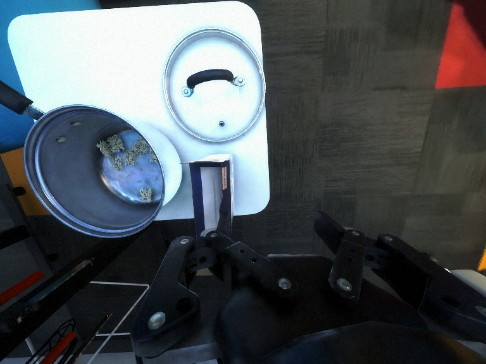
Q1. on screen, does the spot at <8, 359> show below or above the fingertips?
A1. Below.

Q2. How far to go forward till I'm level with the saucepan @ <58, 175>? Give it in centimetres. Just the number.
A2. 7.6

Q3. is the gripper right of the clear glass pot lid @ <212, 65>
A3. Yes.

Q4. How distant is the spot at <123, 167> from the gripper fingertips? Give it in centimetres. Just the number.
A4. 28.8

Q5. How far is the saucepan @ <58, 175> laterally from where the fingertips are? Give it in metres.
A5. left 0.297

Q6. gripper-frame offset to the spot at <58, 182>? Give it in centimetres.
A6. left 29.6, up 1.7, forward 7.2

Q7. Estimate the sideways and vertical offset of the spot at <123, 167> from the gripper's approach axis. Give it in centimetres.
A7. left 25.0, up 2.8

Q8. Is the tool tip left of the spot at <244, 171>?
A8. No.

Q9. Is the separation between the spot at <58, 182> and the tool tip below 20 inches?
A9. Yes.

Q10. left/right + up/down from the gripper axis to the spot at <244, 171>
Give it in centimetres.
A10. left 2.3, up 1.9

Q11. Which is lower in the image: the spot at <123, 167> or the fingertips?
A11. The fingertips.

